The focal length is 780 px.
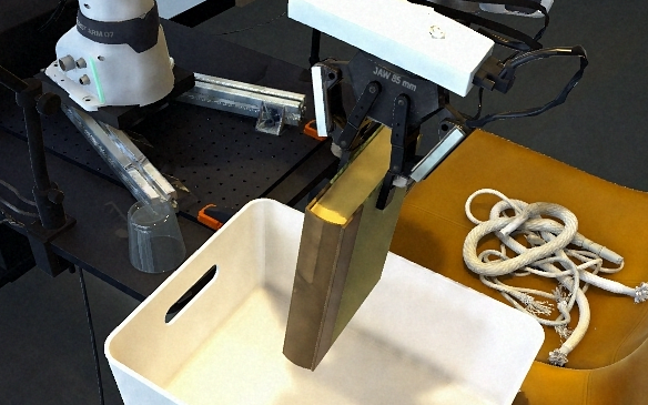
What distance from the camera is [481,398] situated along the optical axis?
3.082 feet

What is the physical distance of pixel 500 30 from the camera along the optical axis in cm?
53.0

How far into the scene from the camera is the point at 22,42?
1346 millimetres

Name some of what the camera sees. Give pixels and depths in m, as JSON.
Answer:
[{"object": "short white cord", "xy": [530, 302], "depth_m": 1.067}, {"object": "green hardback book", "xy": [316, 309], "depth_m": 0.672}, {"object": "thick white rope", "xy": [535, 210], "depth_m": 1.180}, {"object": "white ropes", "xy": [589, 264], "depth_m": 1.105}, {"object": "drinking glass", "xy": [155, 242], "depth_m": 1.008}, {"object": "medium white cord", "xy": [569, 306], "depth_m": 1.076}]

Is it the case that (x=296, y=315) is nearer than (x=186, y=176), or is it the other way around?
(x=296, y=315)

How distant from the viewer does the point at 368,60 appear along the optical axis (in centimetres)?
59.9

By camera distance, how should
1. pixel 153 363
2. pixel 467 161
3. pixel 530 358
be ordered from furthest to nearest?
pixel 467 161, pixel 153 363, pixel 530 358

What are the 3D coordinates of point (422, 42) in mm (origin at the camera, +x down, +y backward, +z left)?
(-99, -482, -61)

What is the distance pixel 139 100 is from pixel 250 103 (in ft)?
0.603

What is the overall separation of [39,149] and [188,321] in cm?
30.7

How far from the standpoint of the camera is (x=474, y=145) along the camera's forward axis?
4.392 ft

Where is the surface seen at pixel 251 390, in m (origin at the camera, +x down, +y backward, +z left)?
(0.228, -0.937, 0.088)

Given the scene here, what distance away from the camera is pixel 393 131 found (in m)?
0.605

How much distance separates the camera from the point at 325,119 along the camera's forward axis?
2.071 feet

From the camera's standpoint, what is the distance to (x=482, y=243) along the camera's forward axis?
1.188m

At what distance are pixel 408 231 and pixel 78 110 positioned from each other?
562mm

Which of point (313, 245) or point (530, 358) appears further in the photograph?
point (530, 358)

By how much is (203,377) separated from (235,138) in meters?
0.451
